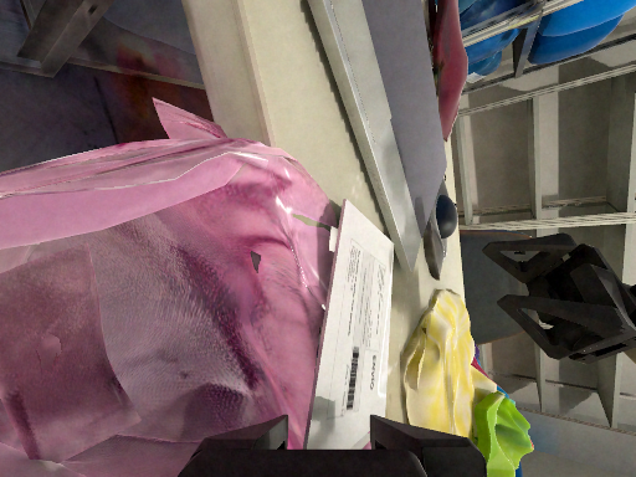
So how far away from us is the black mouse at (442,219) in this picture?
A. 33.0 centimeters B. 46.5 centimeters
B
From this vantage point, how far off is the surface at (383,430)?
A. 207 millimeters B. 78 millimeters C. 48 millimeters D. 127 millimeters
D
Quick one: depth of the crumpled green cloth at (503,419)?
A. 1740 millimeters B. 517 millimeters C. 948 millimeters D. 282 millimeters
B
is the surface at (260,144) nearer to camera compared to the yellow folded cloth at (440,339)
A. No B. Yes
B
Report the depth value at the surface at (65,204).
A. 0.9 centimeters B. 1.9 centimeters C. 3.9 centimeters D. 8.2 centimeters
D
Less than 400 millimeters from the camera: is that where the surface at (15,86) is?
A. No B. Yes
A
